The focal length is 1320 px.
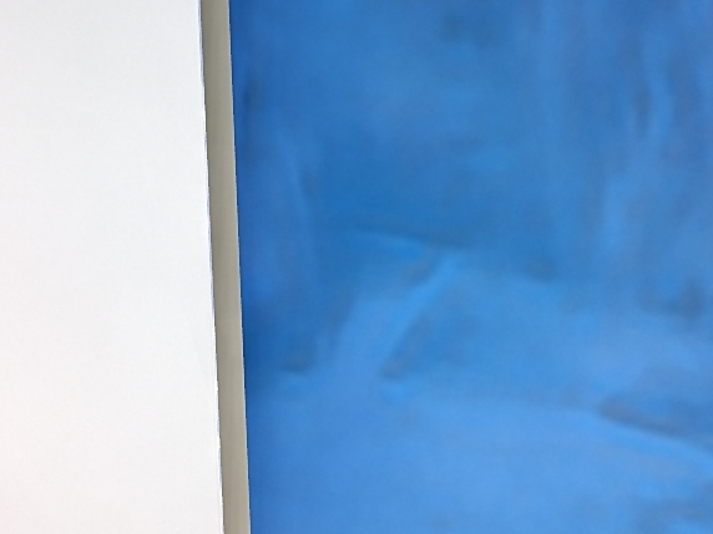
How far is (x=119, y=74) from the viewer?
0.741 ft

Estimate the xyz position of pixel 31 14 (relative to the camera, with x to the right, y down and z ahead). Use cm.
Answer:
(-5.5, -4.3, 22.1)

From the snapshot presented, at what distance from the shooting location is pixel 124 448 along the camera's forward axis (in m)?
0.252

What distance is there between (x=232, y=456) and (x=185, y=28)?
99 millimetres

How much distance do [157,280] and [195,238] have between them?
0.011 metres

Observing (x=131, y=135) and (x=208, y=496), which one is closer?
(x=131, y=135)

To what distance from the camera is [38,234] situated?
0.770 ft

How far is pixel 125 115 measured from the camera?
0.750 ft

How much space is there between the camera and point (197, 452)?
254 mm

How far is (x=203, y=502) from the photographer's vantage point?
0.847 ft

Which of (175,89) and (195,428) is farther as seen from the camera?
(195,428)

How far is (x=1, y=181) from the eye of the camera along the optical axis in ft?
0.756

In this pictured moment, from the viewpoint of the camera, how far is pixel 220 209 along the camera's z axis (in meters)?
0.261

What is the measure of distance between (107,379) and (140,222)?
0.032 m

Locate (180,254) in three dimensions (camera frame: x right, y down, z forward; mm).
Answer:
(-32, -2, 239)

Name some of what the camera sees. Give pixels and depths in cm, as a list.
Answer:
- white metal strip (131, 519): 25.8 cm

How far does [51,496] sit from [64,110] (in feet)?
0.254
